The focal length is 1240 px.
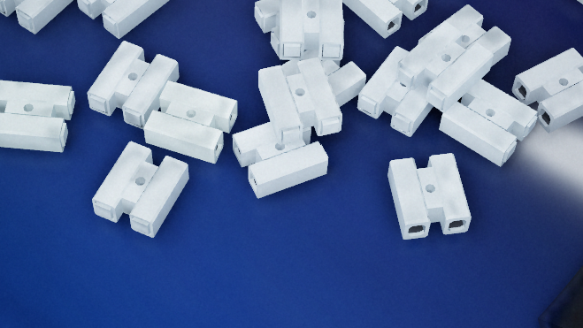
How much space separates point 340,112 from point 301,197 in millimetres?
25

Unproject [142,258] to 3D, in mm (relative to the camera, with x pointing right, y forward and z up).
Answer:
(-38, 319, -24)

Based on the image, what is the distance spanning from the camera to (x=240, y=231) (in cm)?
32.5

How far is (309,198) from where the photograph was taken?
1.085 feet

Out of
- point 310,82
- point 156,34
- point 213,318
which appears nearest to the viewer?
point 213,318

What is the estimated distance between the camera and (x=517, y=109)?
33.9cm

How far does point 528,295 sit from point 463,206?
0.028 meters

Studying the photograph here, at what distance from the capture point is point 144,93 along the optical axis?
339mm

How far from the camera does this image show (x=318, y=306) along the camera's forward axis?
1.027 ft

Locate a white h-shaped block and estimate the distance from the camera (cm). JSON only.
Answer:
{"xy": [548, 84], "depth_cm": 34.5}

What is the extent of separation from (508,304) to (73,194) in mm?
117

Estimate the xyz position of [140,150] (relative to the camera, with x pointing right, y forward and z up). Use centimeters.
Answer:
(-4.0, 32.8, 0.3)

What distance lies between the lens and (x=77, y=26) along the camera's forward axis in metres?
0.362

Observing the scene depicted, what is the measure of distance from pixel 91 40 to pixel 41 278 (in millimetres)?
78

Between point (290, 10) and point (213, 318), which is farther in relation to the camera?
point (290, 10)

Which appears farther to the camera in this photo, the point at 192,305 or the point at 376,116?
the point at 376,116

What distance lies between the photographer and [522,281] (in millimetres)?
319

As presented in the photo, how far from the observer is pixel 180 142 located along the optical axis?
1.091 feet
